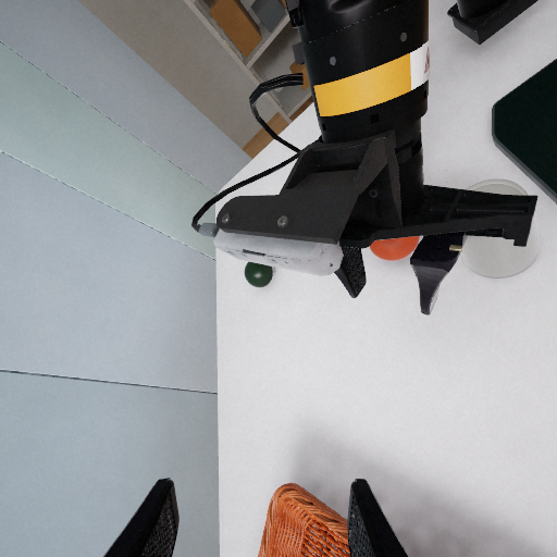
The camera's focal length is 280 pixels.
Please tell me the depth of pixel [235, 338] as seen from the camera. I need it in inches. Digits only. 21.8
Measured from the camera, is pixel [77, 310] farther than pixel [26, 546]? Yes.
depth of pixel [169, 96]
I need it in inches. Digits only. 44.4
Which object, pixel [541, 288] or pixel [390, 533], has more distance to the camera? pixel [541, 288]
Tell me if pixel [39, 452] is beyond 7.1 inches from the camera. Yes.
